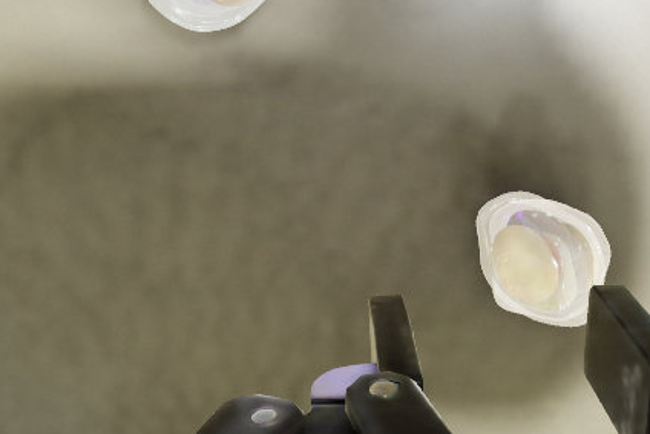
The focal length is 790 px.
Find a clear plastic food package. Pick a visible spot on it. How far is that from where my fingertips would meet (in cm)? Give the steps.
Where the fingertips would meet: pixel (493, 331), depth ≈ 17.1 cm
Clear plastic food package: pixel (552, 286), depth ≈ 24.0 cm
Forward = object depth - fingertip depth = 24.0 - 17.1 = 6.9 cm
Right of the fingertips ≈ 2.9 cm
Down from the fingertips ≈ -1.0 cm
Total distance = √(forward² + right² + down²) = √(6.9² + 2.9² + (-1.0)²) = 7.6 cm
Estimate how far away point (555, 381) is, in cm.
28.7
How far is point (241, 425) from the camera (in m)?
0.115
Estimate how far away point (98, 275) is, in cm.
27.0
